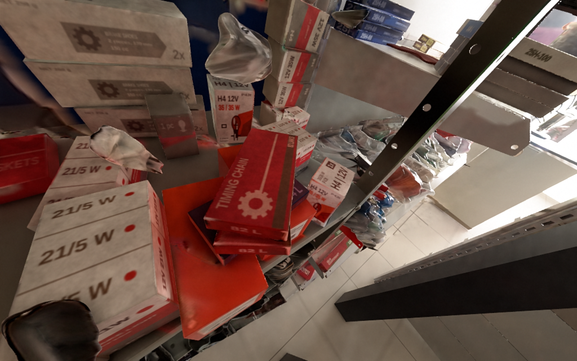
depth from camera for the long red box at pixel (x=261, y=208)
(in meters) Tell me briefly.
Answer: About 0.124 m.
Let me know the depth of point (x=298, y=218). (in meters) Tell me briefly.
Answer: About 0.183 m.
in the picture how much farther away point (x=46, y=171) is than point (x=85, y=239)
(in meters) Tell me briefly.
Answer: Around 0.080 m, I think.
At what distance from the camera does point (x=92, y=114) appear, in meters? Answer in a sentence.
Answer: It's roughly 0.234 m from the lens.
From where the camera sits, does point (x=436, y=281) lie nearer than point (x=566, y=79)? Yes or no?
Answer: No
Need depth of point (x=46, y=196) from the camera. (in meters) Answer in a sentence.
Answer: That's 0.141 m.
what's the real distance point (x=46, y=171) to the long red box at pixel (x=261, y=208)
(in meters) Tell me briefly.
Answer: Somewhere around 0.263 m.
